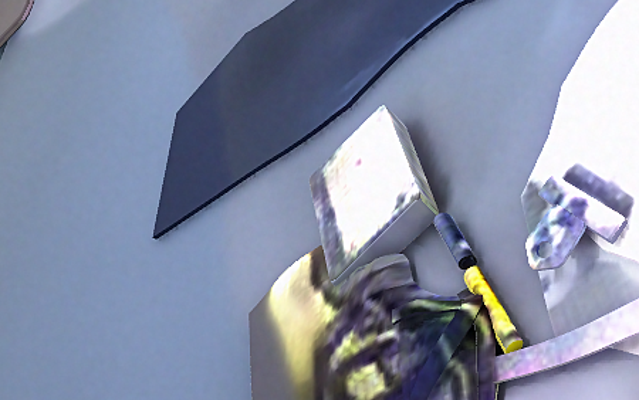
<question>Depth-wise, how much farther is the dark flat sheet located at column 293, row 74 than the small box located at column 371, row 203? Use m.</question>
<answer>Approximately 0.215m</answer>
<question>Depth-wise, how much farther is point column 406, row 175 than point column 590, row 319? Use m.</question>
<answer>Approximately 0.139m</answer>
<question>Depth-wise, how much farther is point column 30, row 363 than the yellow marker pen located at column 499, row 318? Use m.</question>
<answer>Approximately 0.517m</answer>
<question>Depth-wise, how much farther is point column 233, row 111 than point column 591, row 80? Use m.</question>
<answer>Approximately 0.358m</answer>
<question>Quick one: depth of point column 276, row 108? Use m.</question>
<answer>Approximately 0.906m</answer>
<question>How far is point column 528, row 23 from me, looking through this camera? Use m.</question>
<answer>Approximately 0.693m</answer>
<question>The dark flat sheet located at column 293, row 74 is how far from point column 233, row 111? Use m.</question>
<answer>Approximately 0.092m</answer>
